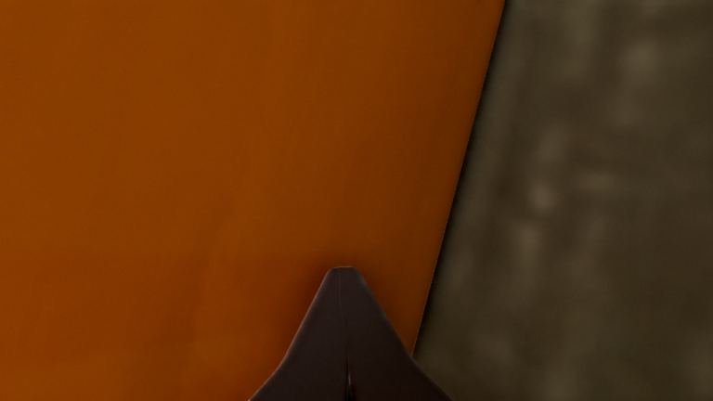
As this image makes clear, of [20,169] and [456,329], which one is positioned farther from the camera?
[456,329]

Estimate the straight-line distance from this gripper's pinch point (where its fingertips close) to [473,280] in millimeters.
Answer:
33

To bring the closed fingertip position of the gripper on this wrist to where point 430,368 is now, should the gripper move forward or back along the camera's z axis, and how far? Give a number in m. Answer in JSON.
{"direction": "forward", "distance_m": 0.023}

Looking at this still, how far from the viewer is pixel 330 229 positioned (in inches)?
4.41

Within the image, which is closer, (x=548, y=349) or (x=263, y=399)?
(x=263, y=399)

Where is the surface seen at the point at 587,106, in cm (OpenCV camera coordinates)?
(4.3, -1.8, 13.3)

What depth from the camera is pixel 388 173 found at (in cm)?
12.2

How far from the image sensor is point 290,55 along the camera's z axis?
0.322 feet

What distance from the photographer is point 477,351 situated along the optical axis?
13.5 cm

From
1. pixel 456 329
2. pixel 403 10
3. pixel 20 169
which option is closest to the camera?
pixel 20 169

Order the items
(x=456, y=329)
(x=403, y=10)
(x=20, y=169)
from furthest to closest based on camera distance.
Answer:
(x=456, y=329)
(x=403, y=10)
(x=20, y=169)

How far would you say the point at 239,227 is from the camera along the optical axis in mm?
96

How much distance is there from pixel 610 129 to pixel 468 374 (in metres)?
0.052

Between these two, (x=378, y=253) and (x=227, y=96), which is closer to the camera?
(x=227, y=96)

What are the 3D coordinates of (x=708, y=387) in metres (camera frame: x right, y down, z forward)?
(0.055, 0.029, 0.112)

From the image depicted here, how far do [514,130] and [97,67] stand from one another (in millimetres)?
87

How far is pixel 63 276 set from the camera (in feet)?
0.252

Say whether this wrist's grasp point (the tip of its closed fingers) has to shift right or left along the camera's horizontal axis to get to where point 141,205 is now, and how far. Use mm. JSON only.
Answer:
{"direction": "left", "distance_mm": 23}

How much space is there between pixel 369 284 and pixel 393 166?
2.1 centimetres

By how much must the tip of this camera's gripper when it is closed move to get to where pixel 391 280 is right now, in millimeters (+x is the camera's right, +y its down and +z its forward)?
(8, -1, 12)

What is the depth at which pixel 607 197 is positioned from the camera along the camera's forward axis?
0.127 metres

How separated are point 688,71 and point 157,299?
0.096 metres

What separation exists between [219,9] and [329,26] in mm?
21

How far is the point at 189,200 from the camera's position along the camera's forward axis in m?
0.089

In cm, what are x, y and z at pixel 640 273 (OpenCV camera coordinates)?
(4.8, 1.2, 12.1)

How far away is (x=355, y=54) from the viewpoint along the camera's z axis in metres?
0.110
